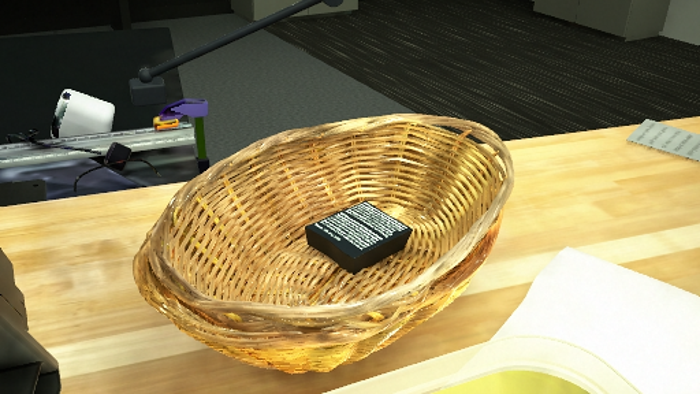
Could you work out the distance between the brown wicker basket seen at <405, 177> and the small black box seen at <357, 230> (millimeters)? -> 75 millimetres
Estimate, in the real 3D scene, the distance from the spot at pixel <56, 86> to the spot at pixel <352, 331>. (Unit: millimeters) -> 1164 millimetres
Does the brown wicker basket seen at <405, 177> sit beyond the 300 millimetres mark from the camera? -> Yes
